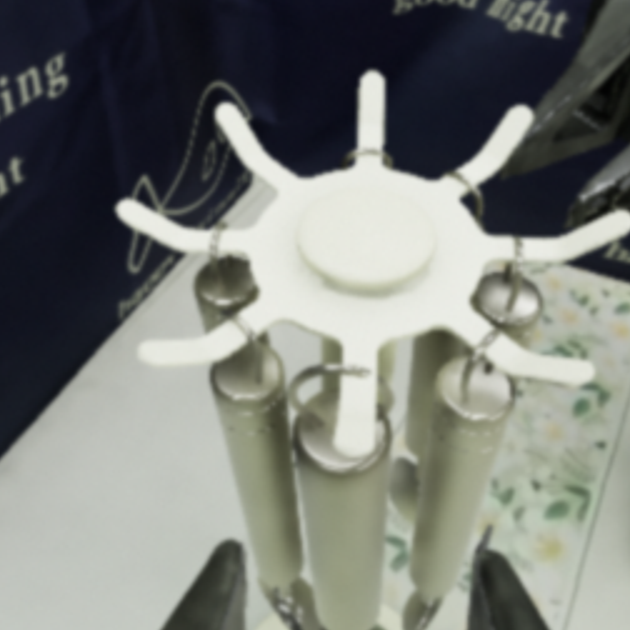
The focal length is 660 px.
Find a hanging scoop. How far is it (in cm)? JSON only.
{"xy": [436, 551], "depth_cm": 17.0}
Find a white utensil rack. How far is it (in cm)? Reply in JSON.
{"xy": [373, 283], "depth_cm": 12.3}
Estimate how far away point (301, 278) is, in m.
0.13
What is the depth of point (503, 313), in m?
0.14
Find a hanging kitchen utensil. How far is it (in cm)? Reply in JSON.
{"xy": [261, 373], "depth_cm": 12.7}
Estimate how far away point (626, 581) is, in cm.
46.7
